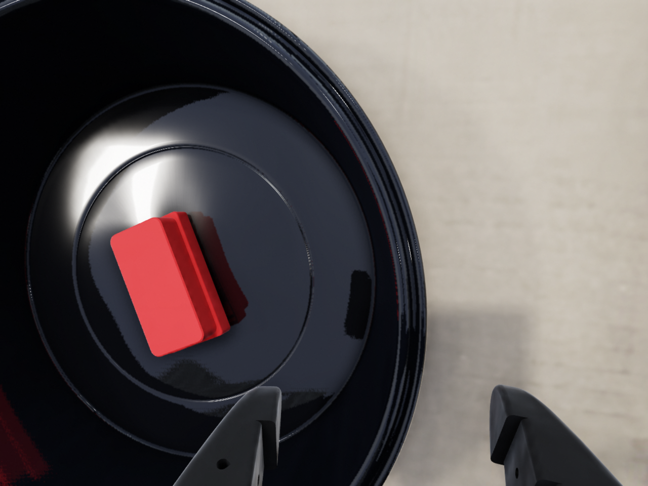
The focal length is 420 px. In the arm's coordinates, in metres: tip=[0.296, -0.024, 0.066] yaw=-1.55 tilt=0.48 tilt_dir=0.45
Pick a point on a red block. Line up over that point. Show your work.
Red block: pixel (178, 282)
Spot straight below the gripper: (384, 342)
Error right in the picture: about -0.057 m
Error up in the picture: about 0.008 m
Picture right, in the arm's axes = (cos(yaw), sin(yaw)) = (cos(-1.55), sin(-1.55)) = (0.021, -1.000)
Picture up, in the arm's axes = (-sin(yaw), cos(yaw)) = (1.000, 0.021)
Move = error right * picture right + error up * picture up = -0.057 * (0.021, -1.000) + 0.008 * (1.000, 0.021) = (0.007, 0.057) m
Target = tip + move = (0.296, -0.024) + (0.007, 0.057) = (0.303, 0.033) m
Length of the move = sqrt(0.007^2 + 0.057^2) = 0.057 m
Lined up before the move (within 0.02 m)? 0.057 >= 0.02, so no
